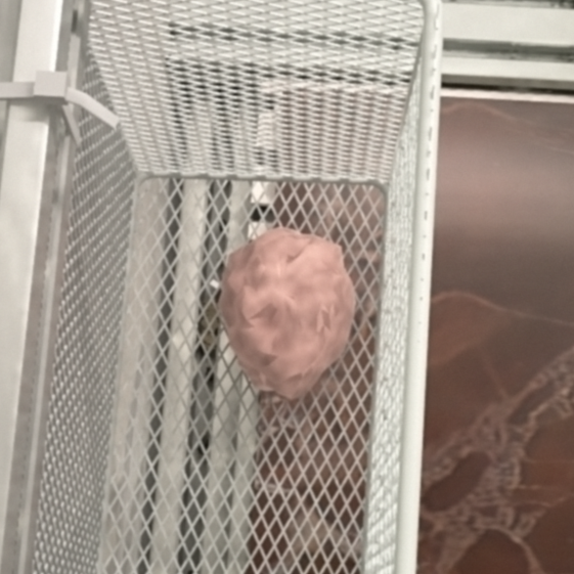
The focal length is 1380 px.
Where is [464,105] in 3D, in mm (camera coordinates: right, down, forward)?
(90, -92, 706)

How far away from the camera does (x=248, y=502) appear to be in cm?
66.9

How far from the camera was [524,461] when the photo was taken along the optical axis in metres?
0.656

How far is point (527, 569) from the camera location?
64.3cm

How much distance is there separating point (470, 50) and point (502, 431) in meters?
0.202

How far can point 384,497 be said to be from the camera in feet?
1.250

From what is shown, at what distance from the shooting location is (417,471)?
29.6 centimetres

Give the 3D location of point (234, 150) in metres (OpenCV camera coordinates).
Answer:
(-0.017, -0.045, 0.464)

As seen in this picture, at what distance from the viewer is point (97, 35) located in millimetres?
374

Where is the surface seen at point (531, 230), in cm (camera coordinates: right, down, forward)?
(12.2, -2.8, 68.7)

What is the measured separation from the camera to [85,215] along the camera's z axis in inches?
15.63

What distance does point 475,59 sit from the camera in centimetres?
71.3

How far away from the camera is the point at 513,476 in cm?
65.5
